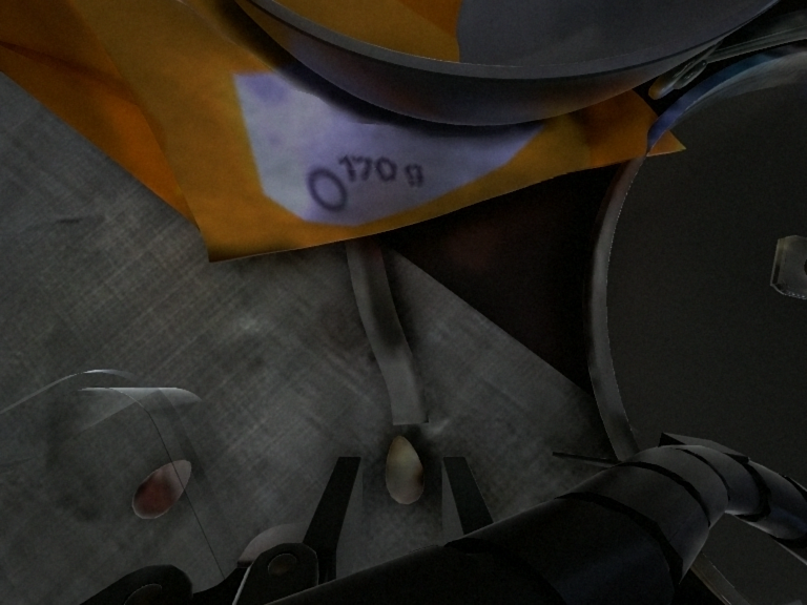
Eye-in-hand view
Measured across, the almond located at 409,470 comes to 1.2 centimetres.
